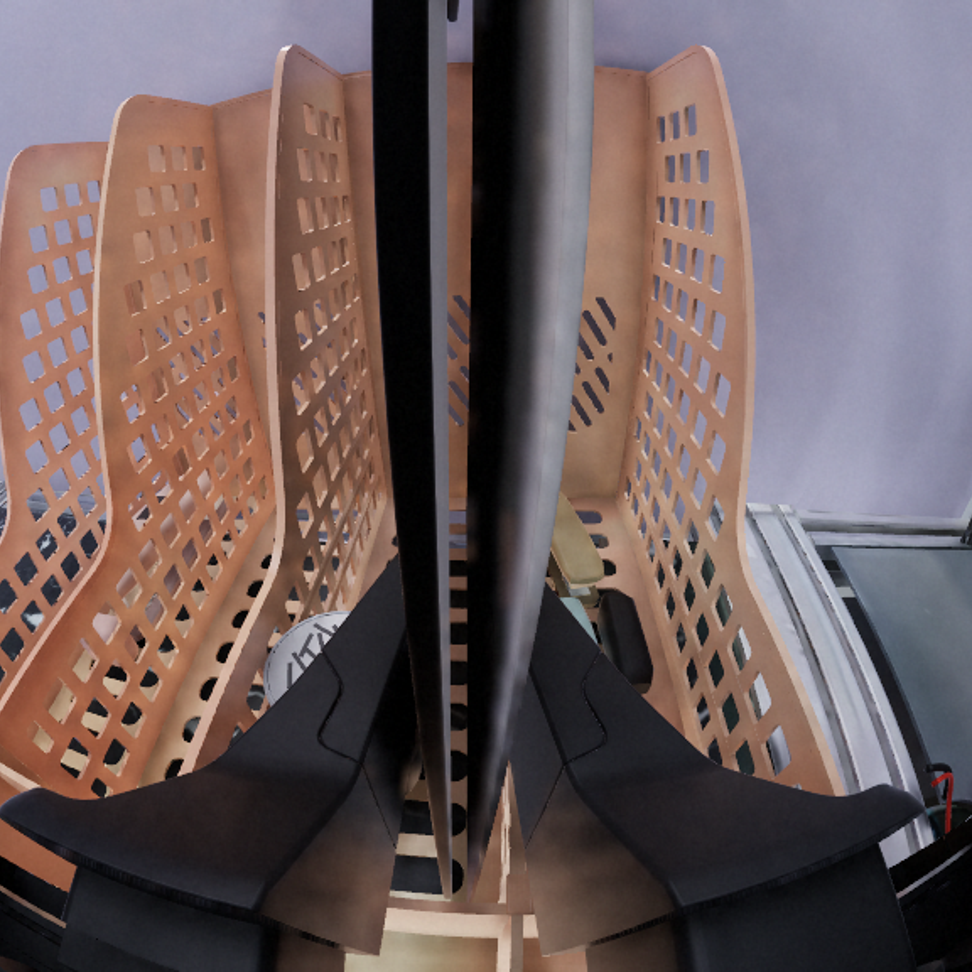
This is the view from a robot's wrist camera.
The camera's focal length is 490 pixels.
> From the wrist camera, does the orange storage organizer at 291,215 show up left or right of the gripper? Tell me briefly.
From what I can see, left.
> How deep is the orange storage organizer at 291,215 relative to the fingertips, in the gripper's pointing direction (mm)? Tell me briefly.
113mm forward.
